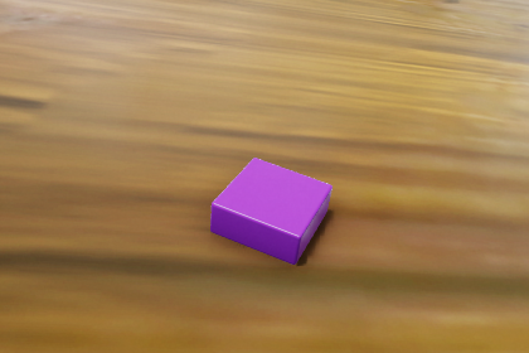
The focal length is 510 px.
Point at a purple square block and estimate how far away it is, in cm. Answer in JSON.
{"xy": [243, 213], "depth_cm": 14.1}
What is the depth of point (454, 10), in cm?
36.6
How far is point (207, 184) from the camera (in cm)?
16.6
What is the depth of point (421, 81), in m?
0.259
